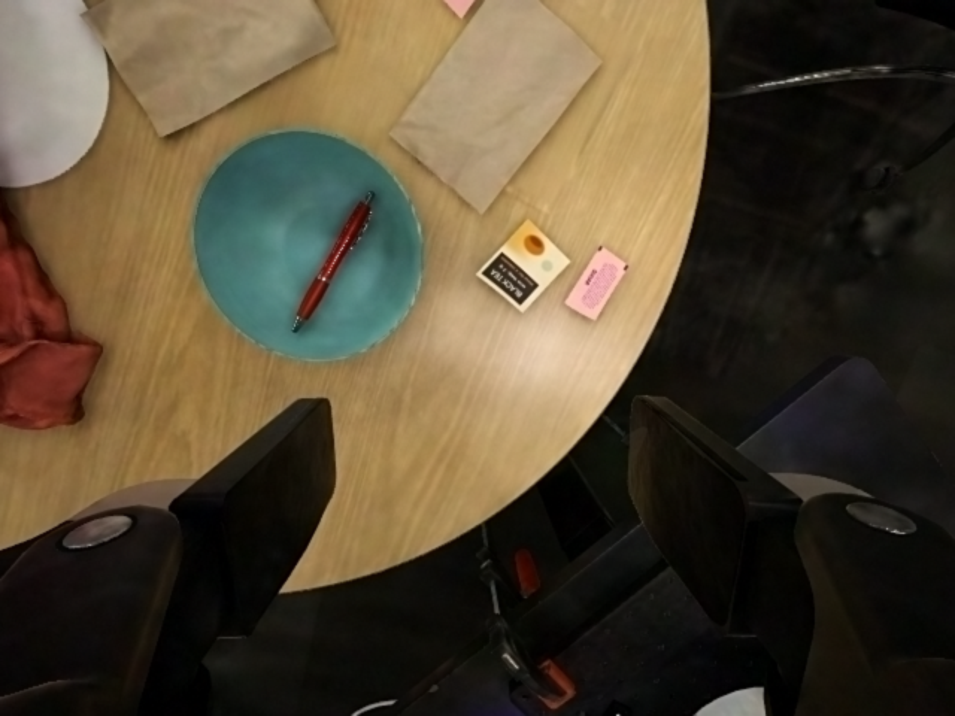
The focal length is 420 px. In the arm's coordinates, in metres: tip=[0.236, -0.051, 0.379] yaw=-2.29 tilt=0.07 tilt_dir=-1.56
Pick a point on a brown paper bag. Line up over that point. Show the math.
Brown paper bag: pixel (478, 154)
Where the gripper would land: (460, 316)
Error right in the image ≈ 0.017 m
Error up in the image ≈ 0.143 m
Image right, in the arm's axes = (cos(yaw), sin(yaw)) = (cos(-2.29), sin(-2.29)) = (-0.659, -0.752)
Image up, in the arm's axes = (-sin(yaw), cos(yaw)) = (0.752, -0.659)
Move = error right × image right + error up × image up = 0.017 × (-0.659, -0.752) + 0.143 × (0.752, -0.659) = (0.096, -0.107) m
Target = tip + move = (0.236, -0.051) + (0.096, -0.107) = (0.332, -0.158) m
Distance to move = √(0.096² + (-0.107)²) = 0.144 m
Lined up before the move (within 0.02 m)? 0.144 ≥ 0.02, so no
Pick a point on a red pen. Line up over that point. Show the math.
Red pen: pixel (320, 290)
Where the gripper would land: (460, 316)
Error right in the image ≈ -0.120 m
Error up in the image ≈ 0.026 m
Image right, in the arm's axes = (cos(yaw), sin(yaw)) = (cos(-2.29), sin(-2.29)) = (-0.659, -0.752)
Image up, in the arm's axes = (-sin(yaw), cos(yaw)) = (0.752, -0.659)
Move = error right × image right + error up × image up = -0.120 × (-0.659, -0.752) + 0.026 × (0.752, -0.659) = (0.099, 0.073) m
Target = tip + move = (0.236, -0.051) + (0.099, 0.073) = (0.335, 0.022) m
Distance to move = √(0.099² + 0.073²) = 0.123 m
Lined up before the move (within 0.02 m)? 0.123 ≥ 0.02, so no
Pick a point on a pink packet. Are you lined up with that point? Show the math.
Pink packet: pixel (594, 294)
Where the gripper would land: (460, 316)
Error right in the image ≈ 0.127 m
Error up in the image ≈ 0.020 m
Image right, in the arm's axes = (cos(yaw), sin(yaw)) = (cos(-2.29), sin(-2.29)) = (-0.659, -0.752)
Image up, in the arm's axes = (-sin(yaw), cos(yaw)) = (0.752, -0.659)
Move = error right × image right + error up × image up = 0.127 × (-0.659, -0.752) + 0.020 × (0.752, -0.659) = (-0.069, -0.109) m
Target = tip + move = (0.236, -0.051) + (-0.069, -0.109) = (0.167, -0.160) m
Distance to move = √((-0.069)² + (-0.109)²) = 0.129 m
Lined up (within 0.02 m)? 0.129 ≥ 0.02, so no
